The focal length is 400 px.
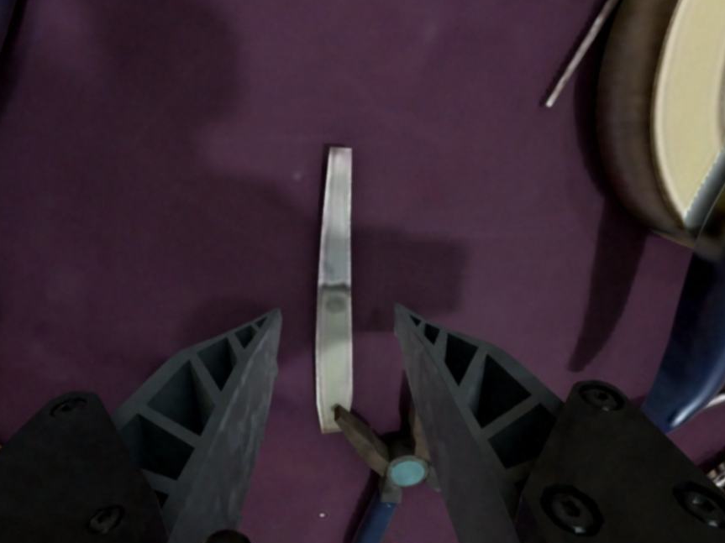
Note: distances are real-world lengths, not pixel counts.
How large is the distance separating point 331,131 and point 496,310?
83 mm

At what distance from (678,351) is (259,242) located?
0.415ft

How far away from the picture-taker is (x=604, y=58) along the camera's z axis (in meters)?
0.111

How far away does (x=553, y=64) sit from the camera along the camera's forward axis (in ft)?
0.375

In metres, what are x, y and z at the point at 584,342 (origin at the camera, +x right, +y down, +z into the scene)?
(0.082, 0.026, 0.151)

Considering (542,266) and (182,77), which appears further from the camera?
(542,266)

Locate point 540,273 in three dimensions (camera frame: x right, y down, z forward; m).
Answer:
(0.060, 0.001, 0.139)

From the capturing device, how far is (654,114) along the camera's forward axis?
9.8 centimetres

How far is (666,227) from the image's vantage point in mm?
117

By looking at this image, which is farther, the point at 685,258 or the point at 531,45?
the point at 685,258

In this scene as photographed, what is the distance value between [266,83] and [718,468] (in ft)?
0.759

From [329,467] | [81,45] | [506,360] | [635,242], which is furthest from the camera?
[329,467]

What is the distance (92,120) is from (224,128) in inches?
1.46

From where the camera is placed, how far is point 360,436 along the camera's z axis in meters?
0.144

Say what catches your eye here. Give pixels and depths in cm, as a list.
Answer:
- narrow off-white strip (336, 372): 14.1 cm
- thin rod (570, 69): 11.1 cm
- blue handled pliers (404, 467): 14.9 cm

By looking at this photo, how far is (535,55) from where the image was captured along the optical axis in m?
0.113

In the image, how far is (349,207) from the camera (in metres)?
0.118

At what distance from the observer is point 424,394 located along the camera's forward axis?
88mm
